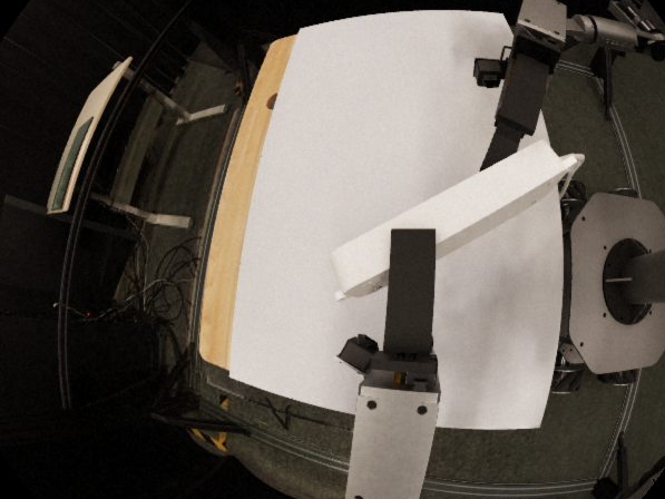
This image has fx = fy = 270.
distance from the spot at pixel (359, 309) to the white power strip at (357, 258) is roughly 19.9 cm
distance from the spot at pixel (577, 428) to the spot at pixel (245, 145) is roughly 150.9 cm
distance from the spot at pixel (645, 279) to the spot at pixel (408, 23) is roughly 81.8 cm
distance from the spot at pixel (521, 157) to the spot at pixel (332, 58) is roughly 47.9 cm
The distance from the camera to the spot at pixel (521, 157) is 15.5 cm.
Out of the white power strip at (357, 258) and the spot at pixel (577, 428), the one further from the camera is the spot at pixel (577, 428).
